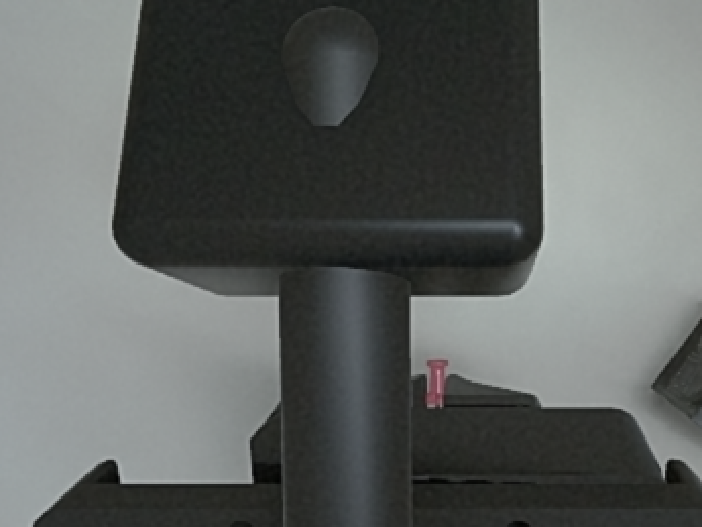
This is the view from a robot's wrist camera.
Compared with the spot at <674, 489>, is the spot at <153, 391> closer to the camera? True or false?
False

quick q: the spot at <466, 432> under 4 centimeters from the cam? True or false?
False

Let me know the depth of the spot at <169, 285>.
29.3 centimeters

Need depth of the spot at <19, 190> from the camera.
30.9 centimeters

